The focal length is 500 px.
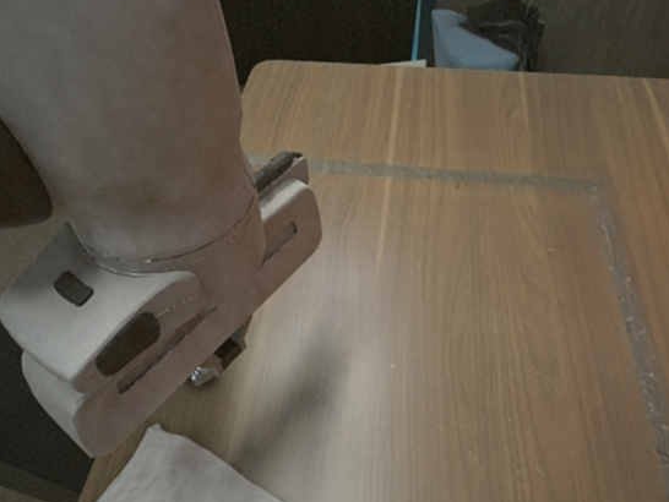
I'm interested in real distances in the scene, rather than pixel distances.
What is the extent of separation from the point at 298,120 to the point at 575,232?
1.218ft

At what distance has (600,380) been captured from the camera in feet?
1.430

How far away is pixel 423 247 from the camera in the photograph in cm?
53.0

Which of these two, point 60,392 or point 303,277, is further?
point 303,277

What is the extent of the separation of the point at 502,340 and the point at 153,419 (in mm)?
321

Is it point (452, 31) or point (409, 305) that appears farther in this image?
point (452, 31)

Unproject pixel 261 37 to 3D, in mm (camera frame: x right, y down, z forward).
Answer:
(-283, -832, 1915)

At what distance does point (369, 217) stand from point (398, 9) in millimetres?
1464

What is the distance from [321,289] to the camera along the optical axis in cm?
50.7

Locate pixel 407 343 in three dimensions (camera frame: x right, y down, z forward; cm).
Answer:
(6.9, 8.7, 46.7)

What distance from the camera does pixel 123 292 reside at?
22.4cm

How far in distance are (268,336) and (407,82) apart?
425 mm

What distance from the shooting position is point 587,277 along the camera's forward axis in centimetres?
49.7

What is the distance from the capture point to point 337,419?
0.431 m

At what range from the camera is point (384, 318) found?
0.484m

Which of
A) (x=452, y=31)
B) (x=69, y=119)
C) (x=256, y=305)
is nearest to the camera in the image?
(x=69, y=119)

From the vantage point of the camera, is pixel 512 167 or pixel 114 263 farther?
pixel 512 167

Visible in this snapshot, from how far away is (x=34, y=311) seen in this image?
228 millimetres

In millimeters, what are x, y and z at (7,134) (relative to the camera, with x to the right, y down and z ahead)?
(-110, -40, 170)

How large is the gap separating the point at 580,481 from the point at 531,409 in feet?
0.205

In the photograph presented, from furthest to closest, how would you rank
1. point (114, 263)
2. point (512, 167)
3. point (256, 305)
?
1. point (512, 167)
2. point (256, 305)
3. point (114, 263)

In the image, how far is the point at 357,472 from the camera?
15.96 inches

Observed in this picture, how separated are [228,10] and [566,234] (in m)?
1.701
